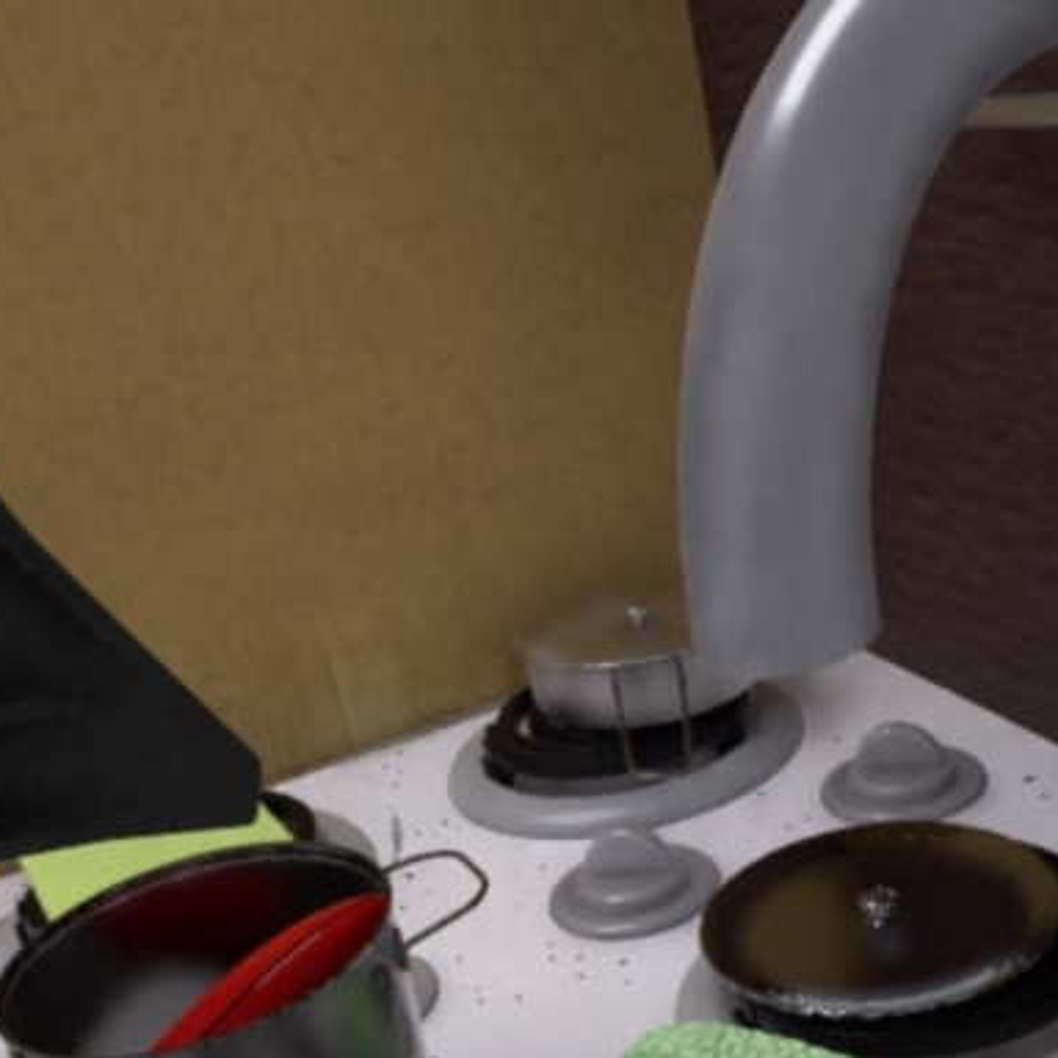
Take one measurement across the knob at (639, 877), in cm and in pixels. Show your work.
Physical span ≈ 3.4 cm
Edges: (613, 941), (657, 837)
Span in the image = sqrt((657 - 613)^2 + (941 - 837)^2) = 113 px
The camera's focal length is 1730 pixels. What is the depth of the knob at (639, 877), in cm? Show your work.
Depth = focal length * physical span / span in the image = 1730 * 3.4 / 113 = 52.1 cm
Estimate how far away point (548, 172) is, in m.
0.64
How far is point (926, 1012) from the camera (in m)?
0.40
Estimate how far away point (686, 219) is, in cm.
66.8
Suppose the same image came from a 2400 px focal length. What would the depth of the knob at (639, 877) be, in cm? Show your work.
Depth = focal length * physical span / span in the image = 2400 * 3.4 / 113 = 72.2 cm
